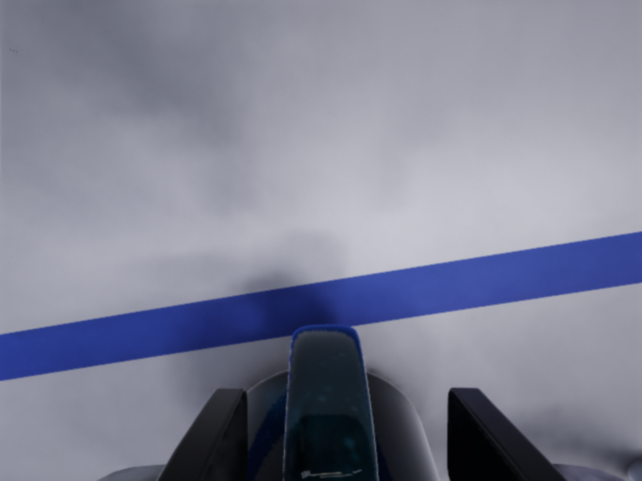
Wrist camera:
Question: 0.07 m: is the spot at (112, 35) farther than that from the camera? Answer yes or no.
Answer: Yes.

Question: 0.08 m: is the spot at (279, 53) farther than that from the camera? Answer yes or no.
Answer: Yes.

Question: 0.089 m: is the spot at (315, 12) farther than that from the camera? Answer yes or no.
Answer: Yes.

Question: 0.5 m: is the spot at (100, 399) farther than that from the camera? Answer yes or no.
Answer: No.

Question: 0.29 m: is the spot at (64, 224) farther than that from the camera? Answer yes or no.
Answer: No.

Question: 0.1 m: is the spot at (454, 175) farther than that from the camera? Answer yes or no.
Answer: Yes.

